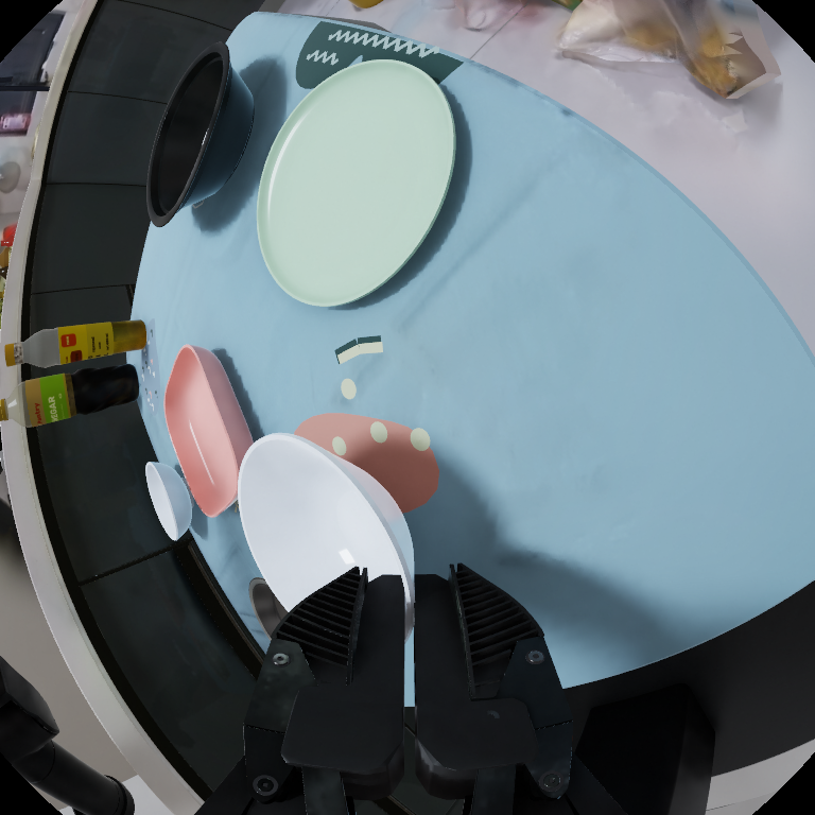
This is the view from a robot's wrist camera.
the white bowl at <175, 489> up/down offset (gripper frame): 7.1 cm down
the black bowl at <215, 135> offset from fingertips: 12.4 cm left, 23.0 cm up, 9.3 cm forward
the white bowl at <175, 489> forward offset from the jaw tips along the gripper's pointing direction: 20.1 cm
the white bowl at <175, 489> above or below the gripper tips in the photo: Above
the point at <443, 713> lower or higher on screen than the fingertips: Lower
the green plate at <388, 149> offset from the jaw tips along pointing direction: 5.5 cm
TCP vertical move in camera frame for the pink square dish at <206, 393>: Up
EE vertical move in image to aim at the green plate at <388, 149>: Up
